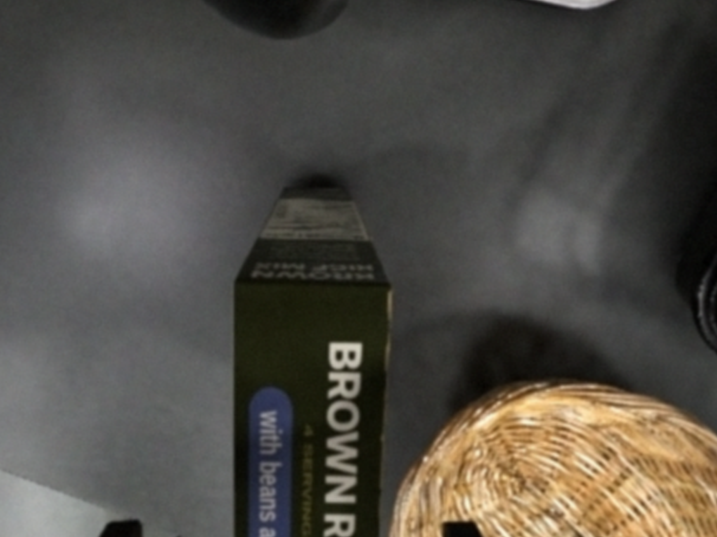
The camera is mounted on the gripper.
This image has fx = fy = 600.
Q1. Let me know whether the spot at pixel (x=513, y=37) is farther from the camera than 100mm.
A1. Yes.

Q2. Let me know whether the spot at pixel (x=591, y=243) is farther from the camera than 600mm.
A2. No.

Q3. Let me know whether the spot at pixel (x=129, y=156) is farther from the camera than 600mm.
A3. No.

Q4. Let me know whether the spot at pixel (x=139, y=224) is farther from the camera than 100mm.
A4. Yes.

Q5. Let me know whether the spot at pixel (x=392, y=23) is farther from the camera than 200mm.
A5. Yes.

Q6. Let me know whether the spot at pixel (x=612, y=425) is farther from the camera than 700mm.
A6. No.

